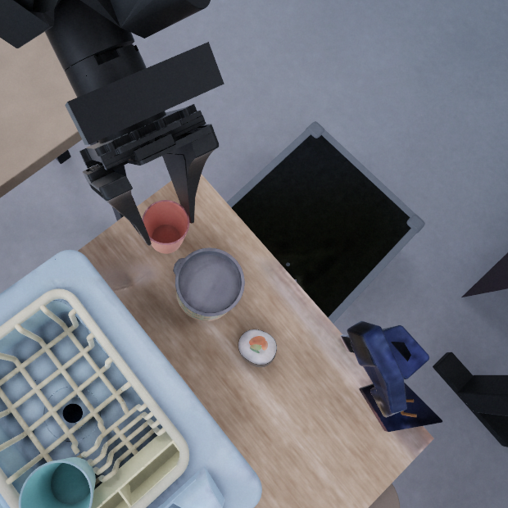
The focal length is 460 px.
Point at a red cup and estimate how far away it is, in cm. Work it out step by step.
Pixel: (160, 224)
Endpoints: (159, 200), (176, 249)
Size in the image = √((176 - 159)² + (249 - 200)²) = 52 px
Physical size ≈ 5.2 cm
Distance from the camera = focal length × physical size / size in the image = 460 × 5.2 / 52 = 46.0 cm
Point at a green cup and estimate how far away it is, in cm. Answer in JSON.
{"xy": [61, 487], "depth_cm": 38.8}
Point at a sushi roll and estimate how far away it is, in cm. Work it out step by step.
Pixel: (255, 341)
Endpoints: (238, 348), (276, 348)
Size in the image = 276 - 238 = 38 px
Physical size ≈ 3.8 cm
Distance from the camera = focal length × physical size / size in the image = 460 × 3.8 / 38 = 46.0 cm
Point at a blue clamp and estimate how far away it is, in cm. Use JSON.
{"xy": [398, 409], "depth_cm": 43.6}
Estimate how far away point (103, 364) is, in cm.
43.7
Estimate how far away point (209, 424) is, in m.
0.383
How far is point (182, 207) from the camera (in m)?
0.437
